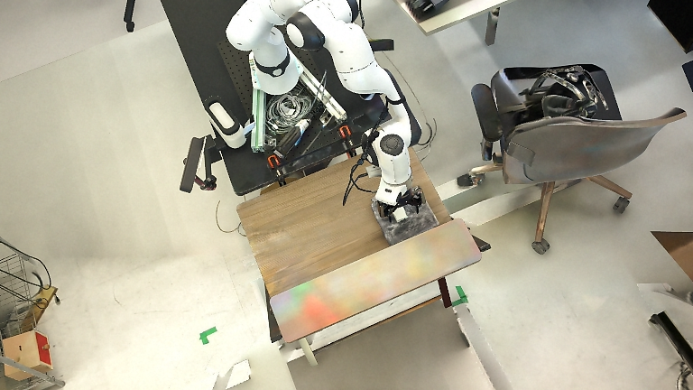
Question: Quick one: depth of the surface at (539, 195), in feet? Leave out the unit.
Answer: 9.8

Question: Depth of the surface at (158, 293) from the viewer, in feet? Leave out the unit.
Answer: 9.7

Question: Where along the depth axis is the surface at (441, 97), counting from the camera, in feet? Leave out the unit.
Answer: 10.7

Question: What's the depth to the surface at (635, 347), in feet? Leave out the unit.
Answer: 8.8

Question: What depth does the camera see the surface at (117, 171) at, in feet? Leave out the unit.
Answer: 10.6

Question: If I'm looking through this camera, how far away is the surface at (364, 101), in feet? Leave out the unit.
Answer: 8.0

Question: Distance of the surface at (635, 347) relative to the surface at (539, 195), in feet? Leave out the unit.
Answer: 2.4

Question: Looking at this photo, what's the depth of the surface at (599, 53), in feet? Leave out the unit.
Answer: 10.7

